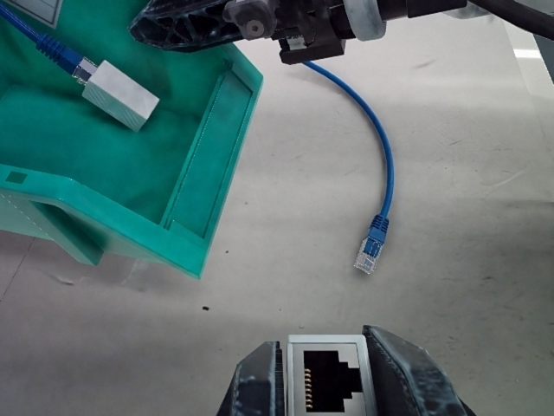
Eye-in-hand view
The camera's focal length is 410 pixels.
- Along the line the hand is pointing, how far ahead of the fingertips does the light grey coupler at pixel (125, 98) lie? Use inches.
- about 5.8 inches
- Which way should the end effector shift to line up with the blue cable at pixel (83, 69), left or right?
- left
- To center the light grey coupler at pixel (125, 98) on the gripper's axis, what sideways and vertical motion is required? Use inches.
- 3.7 inches left, 1.9 inches up
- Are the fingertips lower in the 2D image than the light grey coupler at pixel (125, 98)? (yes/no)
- yes
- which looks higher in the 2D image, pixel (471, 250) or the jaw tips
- pixel (471, 250)
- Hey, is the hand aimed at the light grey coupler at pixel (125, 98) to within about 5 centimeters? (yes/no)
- no
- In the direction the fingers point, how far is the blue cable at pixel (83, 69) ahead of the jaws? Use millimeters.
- about 146 millimeters
